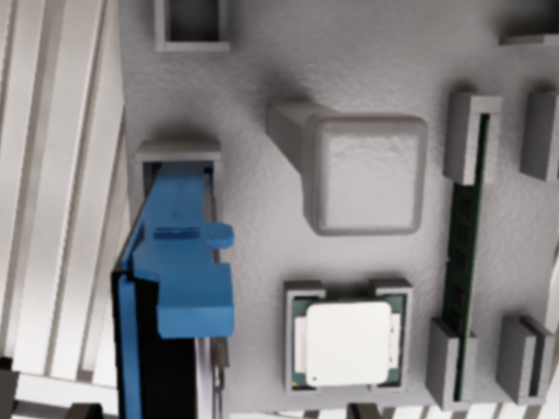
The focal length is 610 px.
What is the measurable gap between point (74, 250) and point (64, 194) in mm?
28

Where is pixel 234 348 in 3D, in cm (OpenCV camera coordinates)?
(-2.2, 7.0, 30.3)

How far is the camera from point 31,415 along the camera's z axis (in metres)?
0.307

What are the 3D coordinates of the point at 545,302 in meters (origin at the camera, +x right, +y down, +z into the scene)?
(0.135, 0.048, 0.317)

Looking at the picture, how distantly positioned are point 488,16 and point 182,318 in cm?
22.5

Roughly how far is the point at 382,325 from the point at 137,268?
0.599 feet

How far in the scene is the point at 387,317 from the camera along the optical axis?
0.289 metres

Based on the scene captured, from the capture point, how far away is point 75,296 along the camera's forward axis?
293mm

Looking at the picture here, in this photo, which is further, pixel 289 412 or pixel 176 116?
pixel 289 412

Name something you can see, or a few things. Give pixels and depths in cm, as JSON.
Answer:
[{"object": "processor chip", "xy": [370, 353], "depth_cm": 29.2}, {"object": "green ram stick", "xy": [455, 282], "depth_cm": 29.5}]

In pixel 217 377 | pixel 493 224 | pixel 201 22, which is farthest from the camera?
pixel 493 224

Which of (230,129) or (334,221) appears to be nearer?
(334,221)

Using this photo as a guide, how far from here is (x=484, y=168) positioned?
26.8 centimetres

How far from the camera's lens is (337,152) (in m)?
0.145

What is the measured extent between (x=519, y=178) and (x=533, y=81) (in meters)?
0.045

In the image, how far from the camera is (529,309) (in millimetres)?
317

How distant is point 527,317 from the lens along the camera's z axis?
12.42 inches

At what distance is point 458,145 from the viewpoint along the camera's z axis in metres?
0.276
